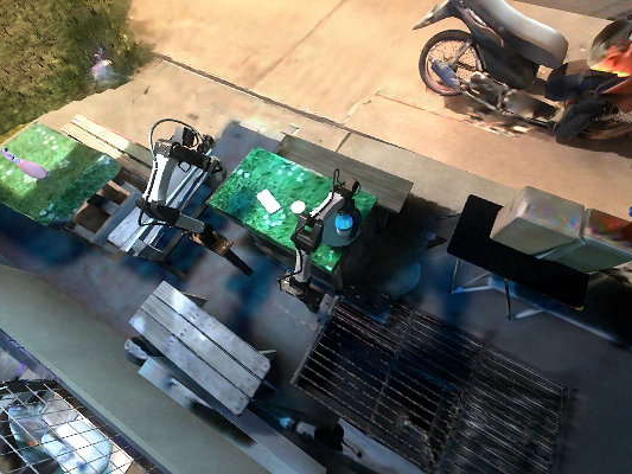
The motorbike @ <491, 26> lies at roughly 1.8 m from the camera.
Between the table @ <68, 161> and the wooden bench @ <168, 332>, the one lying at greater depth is the table.
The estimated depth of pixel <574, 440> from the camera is 1.4 m.
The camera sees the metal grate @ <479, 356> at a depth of 1.6 m.
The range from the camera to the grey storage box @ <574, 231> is 1.2 m.
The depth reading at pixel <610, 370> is 1.5 m.
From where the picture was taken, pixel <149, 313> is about 1.5 m away.
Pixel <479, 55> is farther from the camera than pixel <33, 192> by 0.4 m.
